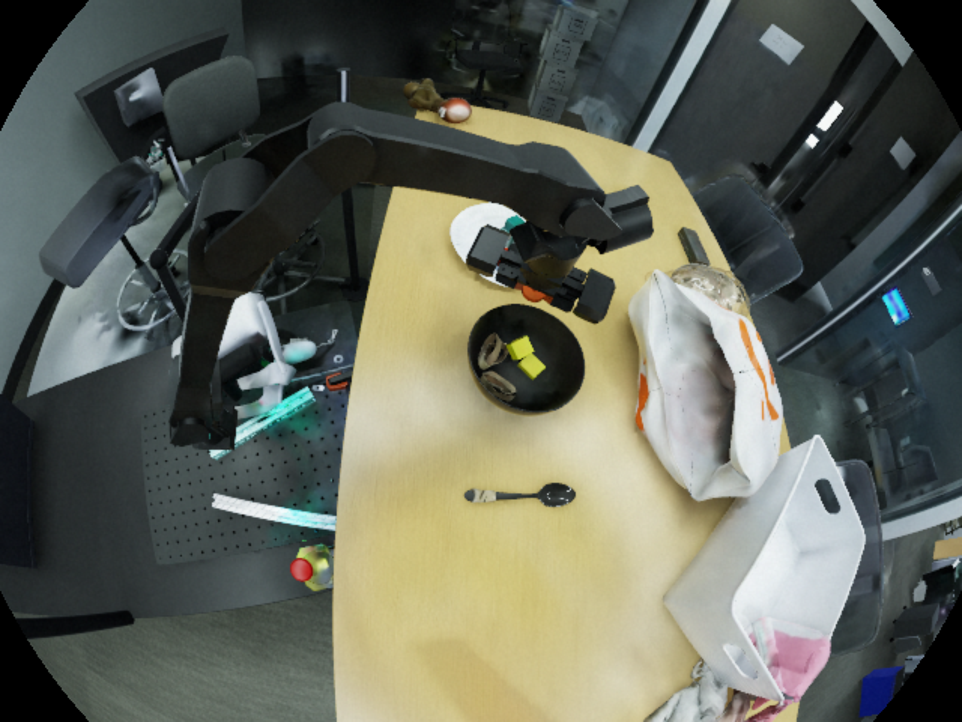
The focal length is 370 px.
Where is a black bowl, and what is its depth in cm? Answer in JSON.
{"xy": [537, 396], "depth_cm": 54.2}
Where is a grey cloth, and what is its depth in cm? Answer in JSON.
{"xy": [683, 704], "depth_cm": 32.5}
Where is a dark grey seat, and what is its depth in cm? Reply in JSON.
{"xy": [232, 100], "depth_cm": 95.8}
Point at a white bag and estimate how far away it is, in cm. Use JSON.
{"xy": [698, 358], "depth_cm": 62.4}
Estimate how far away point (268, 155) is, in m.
0.193
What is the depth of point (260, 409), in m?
0.503
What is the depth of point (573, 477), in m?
0.502
